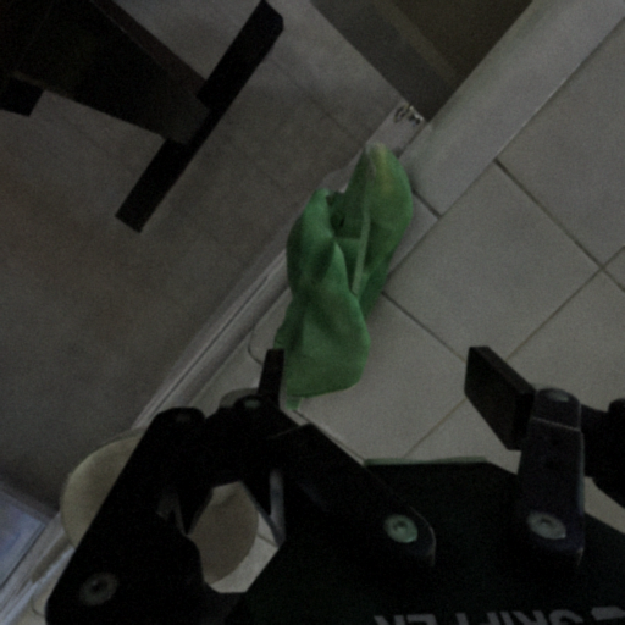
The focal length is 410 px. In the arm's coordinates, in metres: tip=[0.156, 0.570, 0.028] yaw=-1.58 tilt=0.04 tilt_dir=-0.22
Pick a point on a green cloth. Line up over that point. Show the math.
Green cloth: pixel (350, 277)
Spot straight below the gripper: (353, 313)
Gap right in the picture ≈ -0.001 m
Gap up in the picture ≈ 0.020 m
Picture right, in the arm's axes = (cos(yaw), sin(yaw)) = (cos(-1.58), sin(-1.58)) = (-0.009, -1.000)
Picture up, in the arm's axes = (-sin(yaw), cos(yaw)) = (1.000, -0.009)
Move = gap right * picture right + gap up * picture up = -0.001 * (-0.009, -1.000) + 0.020 * (1.000, -0.009) = (0.020, 0.001) m
Target = tip + move = (0.156, 0.570) + (0.020, 0.001) = (0.176, 0.571) m
Length of the move = sqrt(0.020^2 + 0.001^2) = 0.02002 m
Lined up before moving (within 0.02 m)? 0.02002 >= 0.02, so no
